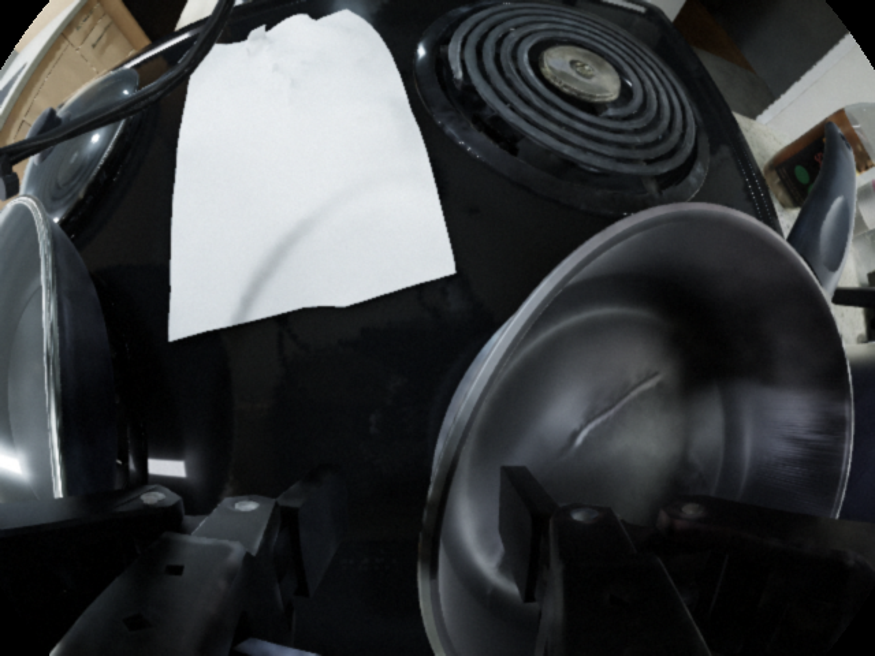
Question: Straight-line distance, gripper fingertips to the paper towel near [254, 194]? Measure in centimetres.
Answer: ~17.9 centimeters

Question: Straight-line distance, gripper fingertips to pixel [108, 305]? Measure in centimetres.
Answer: ~23.2 centimeters

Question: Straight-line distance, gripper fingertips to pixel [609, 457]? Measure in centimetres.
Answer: ~10.0 centimeters

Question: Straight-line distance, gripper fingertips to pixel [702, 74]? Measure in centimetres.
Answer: ~39.8 centimeters

